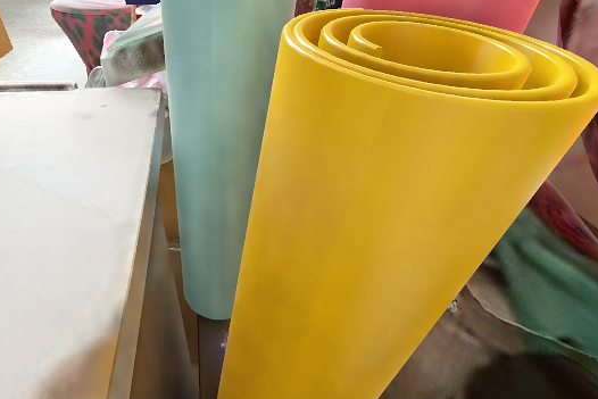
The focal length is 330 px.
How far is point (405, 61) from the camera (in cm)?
8.8
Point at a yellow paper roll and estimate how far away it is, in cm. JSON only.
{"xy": [435, 161], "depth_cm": 5.2}
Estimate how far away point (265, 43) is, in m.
0.109
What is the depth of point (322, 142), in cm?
6.1
